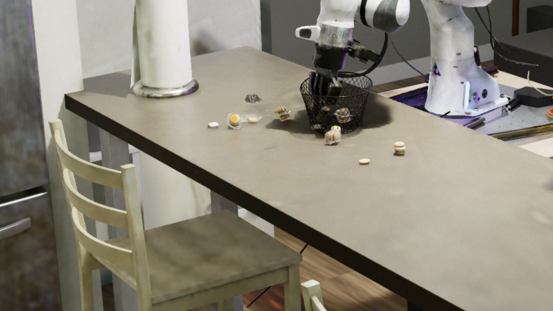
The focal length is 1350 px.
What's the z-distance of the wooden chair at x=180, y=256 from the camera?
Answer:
Approximately 3.29 m.
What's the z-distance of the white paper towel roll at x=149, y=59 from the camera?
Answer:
Approximately 3.54 m.
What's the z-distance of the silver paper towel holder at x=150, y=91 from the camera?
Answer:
Approximately 3.55 m.
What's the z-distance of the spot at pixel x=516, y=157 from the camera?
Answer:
Approximately 3.01 m.
